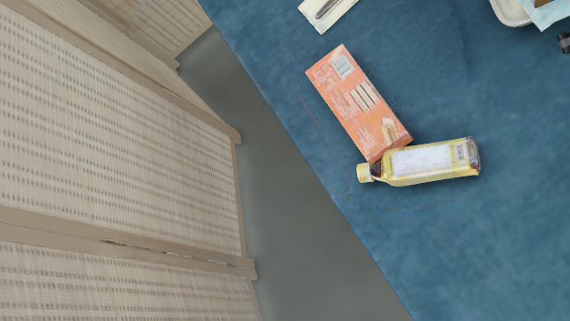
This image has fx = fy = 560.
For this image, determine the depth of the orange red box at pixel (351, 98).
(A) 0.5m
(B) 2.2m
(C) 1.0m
C

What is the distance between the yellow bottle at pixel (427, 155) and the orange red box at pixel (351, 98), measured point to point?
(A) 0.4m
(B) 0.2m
B

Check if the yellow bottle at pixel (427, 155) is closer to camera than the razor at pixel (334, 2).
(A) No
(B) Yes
B

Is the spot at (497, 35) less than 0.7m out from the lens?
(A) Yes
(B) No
B

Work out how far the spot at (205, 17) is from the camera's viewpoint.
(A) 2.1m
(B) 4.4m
A

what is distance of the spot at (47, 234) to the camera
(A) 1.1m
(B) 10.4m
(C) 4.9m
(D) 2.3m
A

